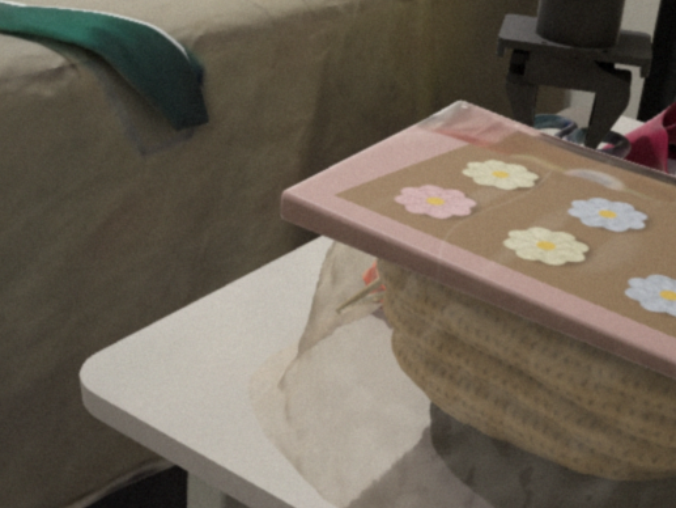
Could you estimate how far the teal fabric strip at (171, 83) is from the camera, in centimetres?
=> About 108.9 cm.
Determine the distance from the point at (258, 151) to the teal fabric strip at (171, 83). Give it in centimetres.
=> roughly 16.2 cm
distance camera the point at (424, 159)
Give it in centimetres.
=> I'd estimate 58.9 cm.
Which would the camera see as farther away: the point at (52, 197) or the pink flowered packet at (655, 295)?
=> The point at (52, 197) is more distant.
distance camera the point at (242, 108)
Give it in centimetres.
=> That's 118.6 cm.
Depth of the point at (566, 265) from the viewer, in centimetres?
=> The camera is 50.2 cm from the point at (566, 265).
Relative to the camera, is the point at (43, 110) farther off than the point at (258, 151)? Write 1 for yes and 0 for no.
=> 0
